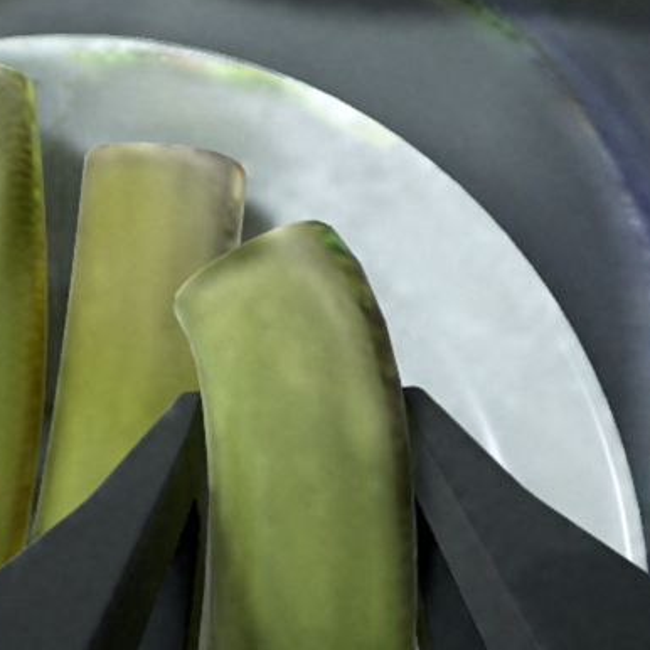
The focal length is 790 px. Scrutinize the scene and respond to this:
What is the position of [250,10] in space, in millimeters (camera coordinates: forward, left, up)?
(164, 16, 67)

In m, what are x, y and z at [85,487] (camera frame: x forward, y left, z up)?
(0.128, 0.038, -0.026)

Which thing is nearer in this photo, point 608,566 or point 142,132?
point 608,566

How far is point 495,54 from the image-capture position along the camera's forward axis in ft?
0.55

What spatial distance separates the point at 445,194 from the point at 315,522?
0.239 ft

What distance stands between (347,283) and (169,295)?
0.05 meters

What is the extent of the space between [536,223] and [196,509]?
0.324 ft

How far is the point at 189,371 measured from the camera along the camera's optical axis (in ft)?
0.43

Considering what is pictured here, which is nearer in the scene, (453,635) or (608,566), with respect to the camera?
(608,566)

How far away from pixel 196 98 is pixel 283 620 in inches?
3.69

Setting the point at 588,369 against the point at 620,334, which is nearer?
the point at 588,369

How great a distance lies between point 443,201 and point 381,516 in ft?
0.23

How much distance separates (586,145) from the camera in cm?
16.7

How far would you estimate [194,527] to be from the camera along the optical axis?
103mm

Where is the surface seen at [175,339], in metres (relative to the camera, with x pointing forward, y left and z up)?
(0.129, 0.024, -0.002)

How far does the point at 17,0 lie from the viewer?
161mm

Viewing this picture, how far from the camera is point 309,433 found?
87 millimetres

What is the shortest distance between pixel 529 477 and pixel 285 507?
7.8 cm

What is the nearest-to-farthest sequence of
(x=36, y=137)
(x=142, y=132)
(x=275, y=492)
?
(x=275, y=492), (x=36, y=137), (x=142, y=132)

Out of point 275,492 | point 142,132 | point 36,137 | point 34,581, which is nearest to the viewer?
point 34,581

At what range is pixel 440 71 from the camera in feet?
0.54

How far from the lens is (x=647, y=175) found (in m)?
0.17

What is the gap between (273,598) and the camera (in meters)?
0.09
